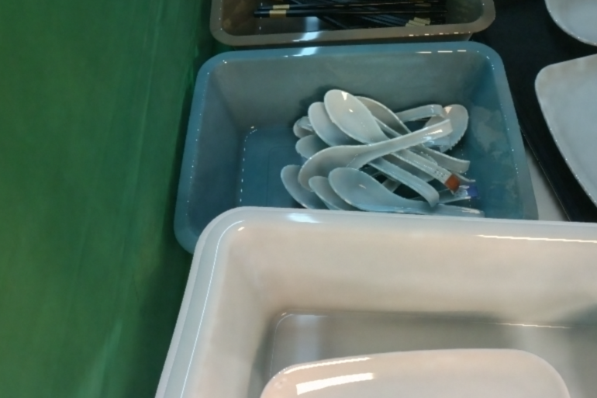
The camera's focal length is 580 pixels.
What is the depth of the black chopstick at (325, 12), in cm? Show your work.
True span: about 23.9 cm
Edge pixels: (253, 14), (448, 11)
Apparent span = sqrt((448 - 253)^2 + (14 - 11)^2) = 195 px
Depth = focal length * true span / apparent span = 580 * 23.9 / 195 = 71.1 cm
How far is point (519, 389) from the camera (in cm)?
44.0
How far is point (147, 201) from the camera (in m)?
0.468
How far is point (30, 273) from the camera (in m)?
0.291
